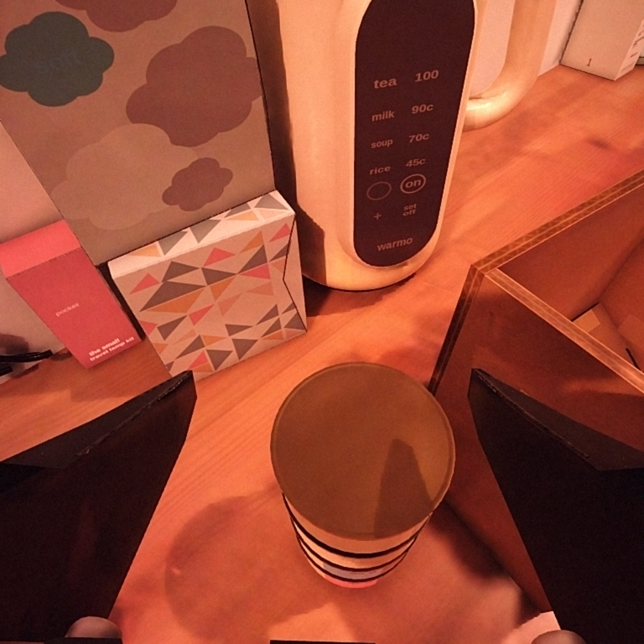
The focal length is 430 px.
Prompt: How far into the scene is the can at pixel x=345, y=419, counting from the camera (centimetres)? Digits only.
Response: 16.3

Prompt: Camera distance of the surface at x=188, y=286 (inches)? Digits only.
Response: 10.1

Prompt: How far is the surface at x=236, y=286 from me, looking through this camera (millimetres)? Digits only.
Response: 277

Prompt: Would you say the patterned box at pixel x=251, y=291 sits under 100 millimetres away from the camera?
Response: No.

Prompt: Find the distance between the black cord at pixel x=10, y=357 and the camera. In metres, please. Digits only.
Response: 0.307

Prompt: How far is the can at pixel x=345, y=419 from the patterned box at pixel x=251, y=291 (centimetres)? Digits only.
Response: 14.8

